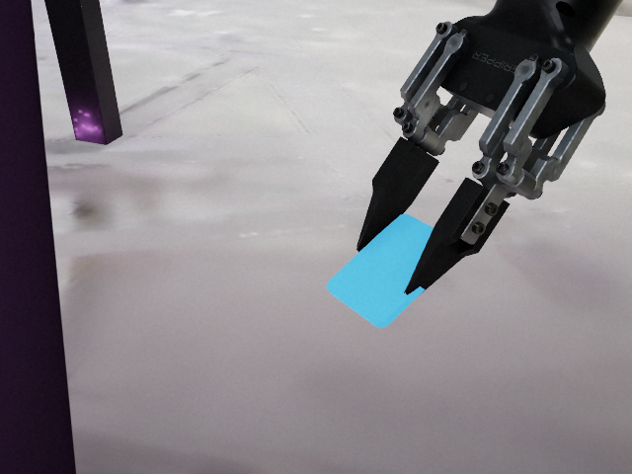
Query: From where the camera sits, does the blue rectangular block at pixel (371, 292) lie nearer than the spot at pixel (626, 3)?
Result: Yes
Query: For this image, is the spot at pixel (418, 95) less than 28 inches away from the camera?
Result: Yes
Query: At what distance from the camera does the spot at pixel (418, 164) appear?
Result: 15.7 inches
Query: Who is nearer to the camera, the spot at pixel (517, 70) or the spot at pixel (420, 146)?
Result: The spot at pixel (517, 70)
Query: From the camera, how far is the spot at pixel (575, 144)?
Result: 13.8 inches
Query: distance the spot at pixel (418, 95) and the blue rectangular block at pixel (371, 292)
Result: 3.8 inches
